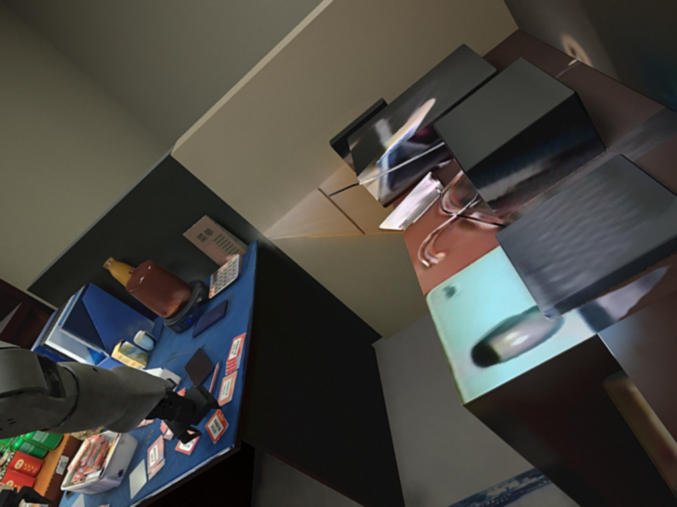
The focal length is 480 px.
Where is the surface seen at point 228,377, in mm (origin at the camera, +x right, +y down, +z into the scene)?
(-296, 333, 1287)

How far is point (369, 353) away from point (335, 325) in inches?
9.17

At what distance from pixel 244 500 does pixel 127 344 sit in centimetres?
87.5

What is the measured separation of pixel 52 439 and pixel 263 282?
2.943 feet

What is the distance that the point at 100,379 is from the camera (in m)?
0.744

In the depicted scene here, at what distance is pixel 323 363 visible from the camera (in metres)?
1.698

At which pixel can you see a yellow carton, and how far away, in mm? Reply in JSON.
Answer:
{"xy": [126, 351], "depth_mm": 1685}

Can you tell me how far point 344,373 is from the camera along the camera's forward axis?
5.838ft

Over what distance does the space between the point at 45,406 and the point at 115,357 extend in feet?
3.794

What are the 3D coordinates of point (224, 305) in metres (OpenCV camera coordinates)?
(-0.374, 0.170, 1.569)

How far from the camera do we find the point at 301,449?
4.327ft

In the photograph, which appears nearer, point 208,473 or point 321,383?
point 321,383

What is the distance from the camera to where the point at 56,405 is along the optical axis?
0.631 metres

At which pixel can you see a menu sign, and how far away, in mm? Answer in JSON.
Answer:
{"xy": [205, 241], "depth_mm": 1715}

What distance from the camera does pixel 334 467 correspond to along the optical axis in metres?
1.397

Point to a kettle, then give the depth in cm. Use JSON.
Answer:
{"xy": [160, 295], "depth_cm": 161.1}

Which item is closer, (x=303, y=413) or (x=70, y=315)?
(x=303, y=413)

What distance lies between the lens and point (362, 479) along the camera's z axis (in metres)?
1.473

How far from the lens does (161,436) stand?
1320 millimetres

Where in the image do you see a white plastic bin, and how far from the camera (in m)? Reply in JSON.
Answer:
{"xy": [121, 461], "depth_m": 1.340}

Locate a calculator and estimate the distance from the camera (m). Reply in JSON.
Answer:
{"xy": [231, 270], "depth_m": 1.684}

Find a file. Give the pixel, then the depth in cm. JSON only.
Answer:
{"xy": [73, 322], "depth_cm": 163.4}
